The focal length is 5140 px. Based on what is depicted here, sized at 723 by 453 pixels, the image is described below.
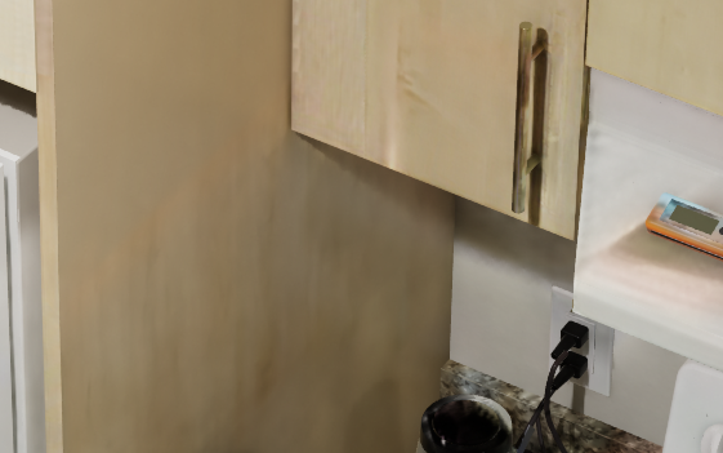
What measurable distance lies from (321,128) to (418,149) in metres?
0.11

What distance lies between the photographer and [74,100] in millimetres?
4412

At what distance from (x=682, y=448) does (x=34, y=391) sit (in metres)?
0.74

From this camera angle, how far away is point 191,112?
15.139 feet

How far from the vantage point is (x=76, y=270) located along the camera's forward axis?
14.863ft

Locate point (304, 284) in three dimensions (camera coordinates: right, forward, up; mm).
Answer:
(-55, 4955, -56)

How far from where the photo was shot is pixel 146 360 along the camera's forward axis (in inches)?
185.62

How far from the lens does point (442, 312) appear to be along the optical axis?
527.1 cm

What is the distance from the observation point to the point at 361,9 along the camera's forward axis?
4664mm

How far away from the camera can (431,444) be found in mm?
5018

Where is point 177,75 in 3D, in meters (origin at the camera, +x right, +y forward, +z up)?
(-0.163, 4.563, 0.134)

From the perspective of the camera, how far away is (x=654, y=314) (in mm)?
4478

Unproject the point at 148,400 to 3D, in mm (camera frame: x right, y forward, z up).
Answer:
(-196, 4749, -161)

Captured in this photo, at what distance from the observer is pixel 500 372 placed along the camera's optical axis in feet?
17.38
